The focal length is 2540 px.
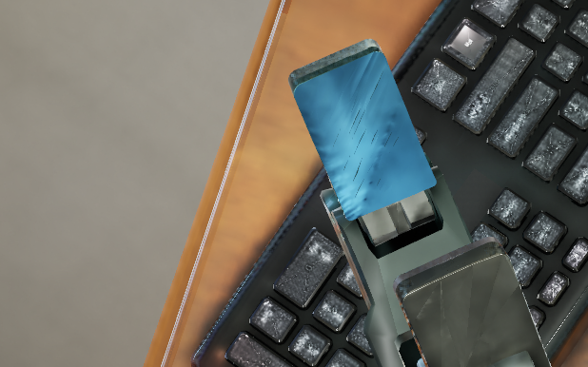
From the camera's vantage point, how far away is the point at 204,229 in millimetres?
1178

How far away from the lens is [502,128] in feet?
3.780

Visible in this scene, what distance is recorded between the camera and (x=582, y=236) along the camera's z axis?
114.1cm

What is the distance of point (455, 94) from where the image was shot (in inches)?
45.61

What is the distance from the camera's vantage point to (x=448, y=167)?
3.790 ft

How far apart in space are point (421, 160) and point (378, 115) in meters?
0.016

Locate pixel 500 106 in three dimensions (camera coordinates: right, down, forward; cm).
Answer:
(9.4, -3.5, 115.7)

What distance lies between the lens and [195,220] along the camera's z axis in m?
1.182

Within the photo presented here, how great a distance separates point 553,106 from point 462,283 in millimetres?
691

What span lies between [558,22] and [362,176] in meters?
0.610

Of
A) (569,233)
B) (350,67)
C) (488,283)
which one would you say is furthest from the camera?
(569,233)

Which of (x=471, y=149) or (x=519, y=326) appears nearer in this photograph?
(x=519, y=326)

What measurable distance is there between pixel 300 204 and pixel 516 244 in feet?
0.329

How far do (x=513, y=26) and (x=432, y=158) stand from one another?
0.072 metres

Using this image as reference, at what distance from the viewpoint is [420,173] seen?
56.6cm

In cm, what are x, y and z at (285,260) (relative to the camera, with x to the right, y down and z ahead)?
(-0.4, 3.5, 115.7)

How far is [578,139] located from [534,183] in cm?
2.8

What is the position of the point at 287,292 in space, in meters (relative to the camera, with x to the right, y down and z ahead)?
(-0.003, 0.049, 1.151)

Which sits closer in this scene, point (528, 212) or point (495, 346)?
point (495, 346)

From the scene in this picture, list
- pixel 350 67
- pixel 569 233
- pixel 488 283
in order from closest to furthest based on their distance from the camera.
1. pixel 488 283
2. pixel 350 67
3. pixel 569 233

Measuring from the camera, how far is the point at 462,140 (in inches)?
45.54

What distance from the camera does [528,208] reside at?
1.144 metres

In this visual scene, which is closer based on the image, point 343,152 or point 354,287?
point 343,152
